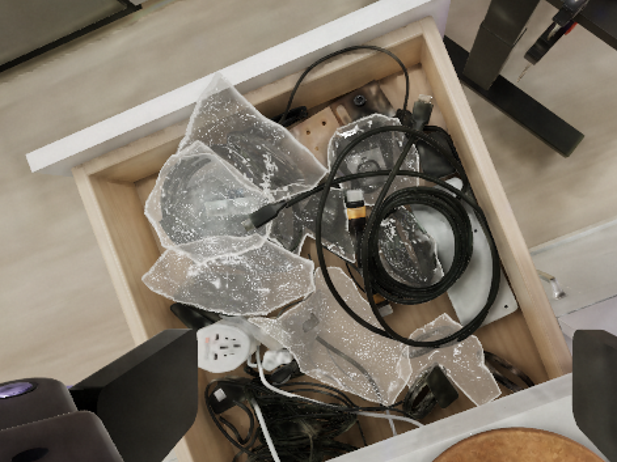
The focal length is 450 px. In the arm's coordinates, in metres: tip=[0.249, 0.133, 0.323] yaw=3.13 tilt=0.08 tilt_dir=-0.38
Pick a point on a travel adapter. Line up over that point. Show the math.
Travel adapter: pixel (227, 340)
Going straight down, the gripper lands at: (402, 250)
Error right in the image ≈ -0.197 m
Error up in the image ≈ -0.104 m
Image right, in the arm's axes = (cos(yaw), sin(yaw)) = (cos(3.13), sin(3.13)) = (-1.000, 0.012)
Image up, in the arm's axes = (-sin(yaw), cos(yaw)) = (-0.012, -1.000)
Move = error right · image right + error up · image up = -0.197 · (-1.000, 0.012) + (-0.104) · (-0.012, -1.000) = (0.198, 0.102) m
Target = tip + move = (0.249, 0.133) + (0.198, 0.102) = (0.447, 0.235) m
Distance to move = √(0.198² + 0.102²) = 0.223 m
Lined up already (within 0.02 m)? 0.223 ≥ 0.02, so no
